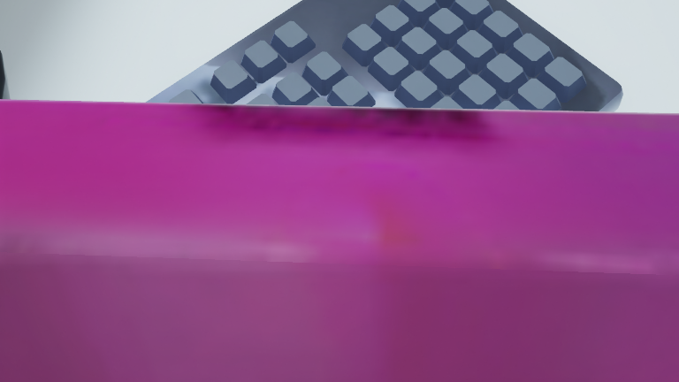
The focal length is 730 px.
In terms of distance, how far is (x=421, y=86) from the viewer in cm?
34.2

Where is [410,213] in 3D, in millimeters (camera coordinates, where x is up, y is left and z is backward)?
(-2, -5, -53)

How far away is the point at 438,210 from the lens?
5.3 centimetres

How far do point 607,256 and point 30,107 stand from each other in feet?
0.170

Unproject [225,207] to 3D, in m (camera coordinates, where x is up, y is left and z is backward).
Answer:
(-0.001, 0.009, -0.055)

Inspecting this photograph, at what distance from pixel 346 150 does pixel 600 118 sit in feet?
0.073

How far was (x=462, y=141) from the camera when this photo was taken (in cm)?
6.0

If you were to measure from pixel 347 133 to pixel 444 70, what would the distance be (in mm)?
293

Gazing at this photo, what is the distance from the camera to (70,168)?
0.195ft

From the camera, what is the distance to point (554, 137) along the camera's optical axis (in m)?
0.060

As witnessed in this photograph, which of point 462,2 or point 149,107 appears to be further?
point 462,2

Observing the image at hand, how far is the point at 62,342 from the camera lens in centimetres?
5.7

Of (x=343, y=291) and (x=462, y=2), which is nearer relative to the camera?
(x=343, y=291)

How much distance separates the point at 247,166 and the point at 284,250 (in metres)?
0.011

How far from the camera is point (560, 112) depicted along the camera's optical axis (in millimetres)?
63

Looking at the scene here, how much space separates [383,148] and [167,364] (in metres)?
0.025

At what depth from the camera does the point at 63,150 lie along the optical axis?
0.202 ft

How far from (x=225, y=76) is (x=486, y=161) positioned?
0.307 metres

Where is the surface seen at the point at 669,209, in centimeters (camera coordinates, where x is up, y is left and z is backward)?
(-0.1, -2.4, -5.3)

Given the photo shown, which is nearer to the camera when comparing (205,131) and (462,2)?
(205,131)

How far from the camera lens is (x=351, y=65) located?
0.361 m
